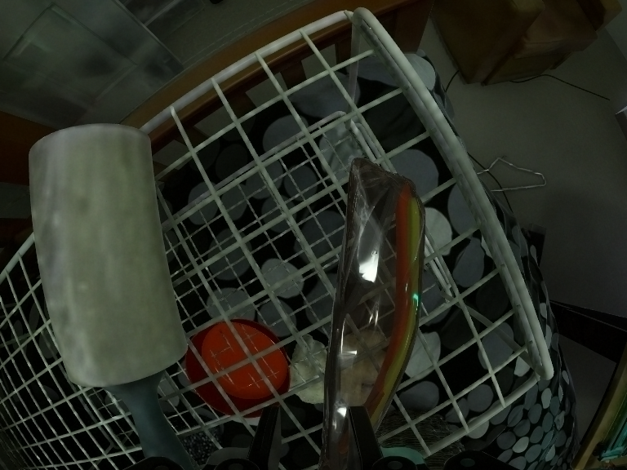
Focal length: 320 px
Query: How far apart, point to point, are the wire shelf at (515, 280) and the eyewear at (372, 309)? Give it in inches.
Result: The distance is about 3.1 inches.
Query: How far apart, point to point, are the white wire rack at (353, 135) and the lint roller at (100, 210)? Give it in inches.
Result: The distance is about 10.9 inches.
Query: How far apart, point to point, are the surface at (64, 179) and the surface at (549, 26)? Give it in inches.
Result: The distance is about 52.9 inches.
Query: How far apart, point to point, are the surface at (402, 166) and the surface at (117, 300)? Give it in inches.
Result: The distance is about 18.2 inches.
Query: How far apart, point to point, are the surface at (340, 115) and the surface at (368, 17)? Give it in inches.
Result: The distance is about 8.0 inches.
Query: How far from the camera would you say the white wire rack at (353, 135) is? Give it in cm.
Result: Its depth is about 33.0 centimetres.
